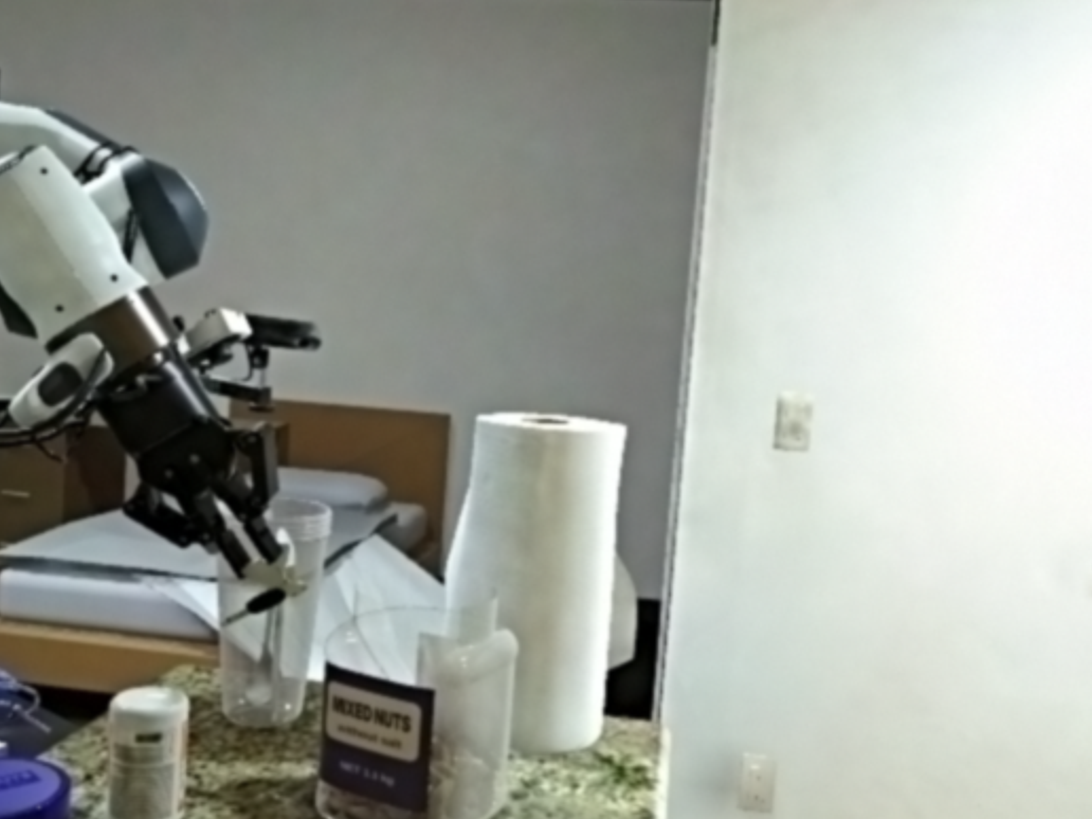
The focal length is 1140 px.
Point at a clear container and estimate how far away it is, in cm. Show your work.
Position in the image: (422, 693)
Opposite edges: (322, 703), (509, 717)
Apparent size = √((509 − 322)² + (717 − 703)²) = 188 px
Physical size ≈ 13.8 cm
Distance from the camera = focal length × physical size / apparent size = 1140 × 13.8 / 188 = 83.7 cm
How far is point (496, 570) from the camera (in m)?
0.979
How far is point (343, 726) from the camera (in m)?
0.805
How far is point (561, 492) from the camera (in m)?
0.958
